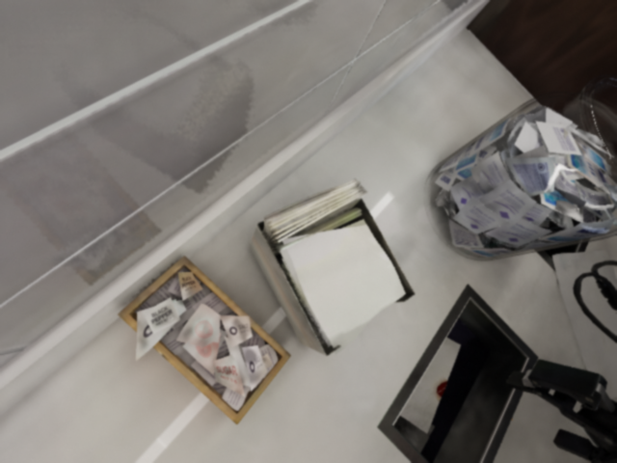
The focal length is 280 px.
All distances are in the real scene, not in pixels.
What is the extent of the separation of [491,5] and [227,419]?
0.99 metres

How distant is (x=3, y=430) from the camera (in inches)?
11.79

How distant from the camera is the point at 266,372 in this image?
1.086 feet

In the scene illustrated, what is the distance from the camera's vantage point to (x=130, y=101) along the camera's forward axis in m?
0.12

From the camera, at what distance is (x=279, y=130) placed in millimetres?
298

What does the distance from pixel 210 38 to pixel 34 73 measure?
0.235ft

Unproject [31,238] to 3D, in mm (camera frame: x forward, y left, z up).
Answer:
(145, 143, -4)

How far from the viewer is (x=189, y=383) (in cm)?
35.6

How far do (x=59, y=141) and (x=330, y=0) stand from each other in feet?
0.57

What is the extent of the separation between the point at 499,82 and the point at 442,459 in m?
0.83

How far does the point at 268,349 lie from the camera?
34.0 centimetres

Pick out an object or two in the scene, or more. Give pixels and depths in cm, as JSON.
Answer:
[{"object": "pepper packet", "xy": [156, 318], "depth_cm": 30.8}, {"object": "wooden box", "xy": [223, 394], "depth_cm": 31.2}, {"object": "napkins", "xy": [304, 221], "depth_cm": 32.4}, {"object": "steel napkin holder", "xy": [297, 313], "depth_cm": 33.5}, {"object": "sugar packet", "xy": [228, 366], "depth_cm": 31.7}]

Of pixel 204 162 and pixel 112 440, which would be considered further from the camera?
pixel 112 440

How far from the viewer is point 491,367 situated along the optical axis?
1.794 feet

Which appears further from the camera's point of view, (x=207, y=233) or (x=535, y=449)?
(x=535, y=449)

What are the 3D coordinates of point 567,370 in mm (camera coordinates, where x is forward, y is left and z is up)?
(291, -269, -145)

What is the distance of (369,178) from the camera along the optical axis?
515 millimetres

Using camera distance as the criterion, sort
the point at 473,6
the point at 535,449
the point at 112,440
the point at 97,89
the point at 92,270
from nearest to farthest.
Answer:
the point at 97,89 < the point at 92,270 < the point at 112,440 < the point at 535,449 < the point at 473,6
